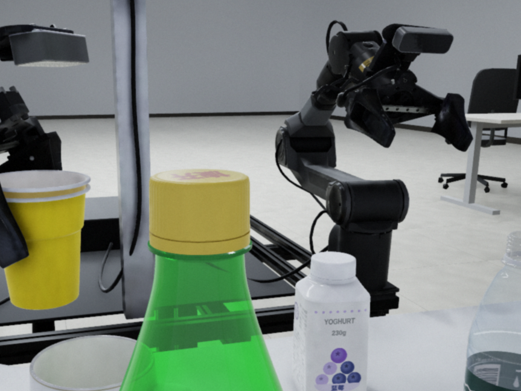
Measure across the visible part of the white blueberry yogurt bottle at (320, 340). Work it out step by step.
Physical size ≈ 7.0 cm
Edge pixels: (292, 339), (368, 342)
Size in the image = √((368 − 292)² + (342 − 339)²) = 76 px
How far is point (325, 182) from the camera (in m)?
0.949
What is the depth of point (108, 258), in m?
1.153
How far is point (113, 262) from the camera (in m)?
1.130
